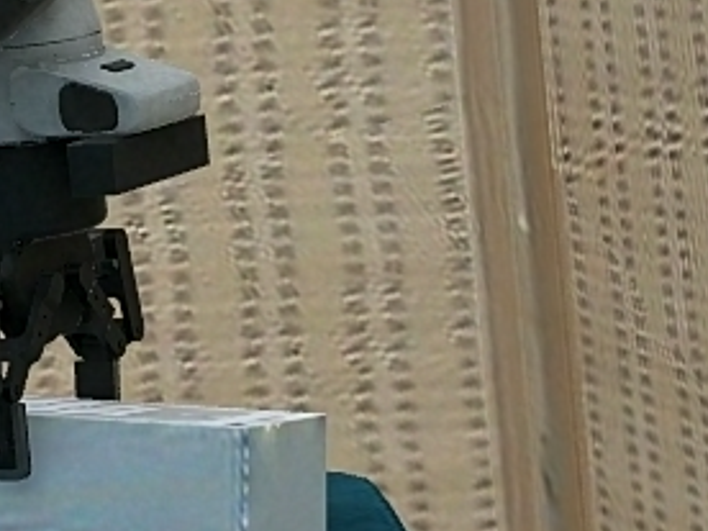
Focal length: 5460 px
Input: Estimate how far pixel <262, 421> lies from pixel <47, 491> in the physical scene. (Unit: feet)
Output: 0.4
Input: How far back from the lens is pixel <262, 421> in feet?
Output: 8.6
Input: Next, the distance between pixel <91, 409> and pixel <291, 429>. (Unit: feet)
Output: 0.4
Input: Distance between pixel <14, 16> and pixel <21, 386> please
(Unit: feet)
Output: 0.6
